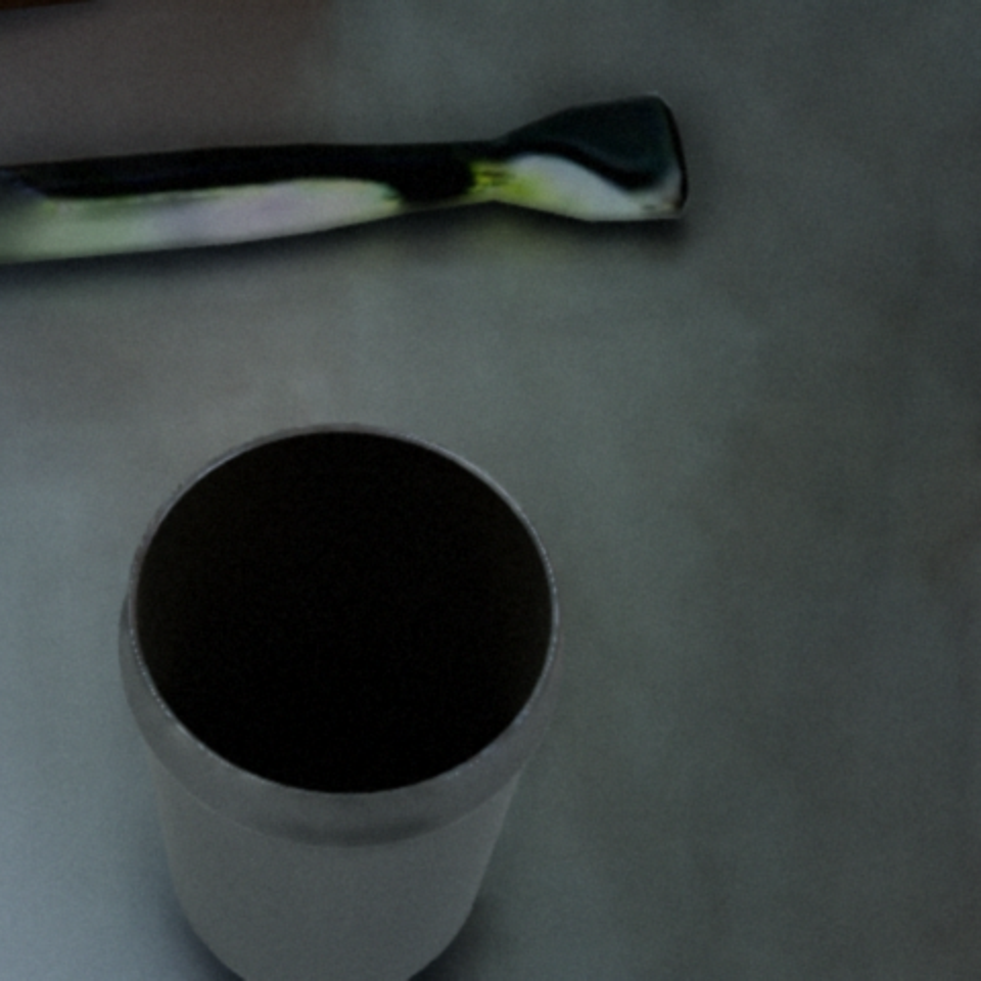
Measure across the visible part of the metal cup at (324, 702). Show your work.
Real size ≈ 5.4 cm
Edge pixels: (126, 702), (555, 702)
Size in pixels = 555 - 126 = 429 px
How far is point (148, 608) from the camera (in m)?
0.52
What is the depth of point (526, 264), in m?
0.63
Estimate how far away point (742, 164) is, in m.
0.64
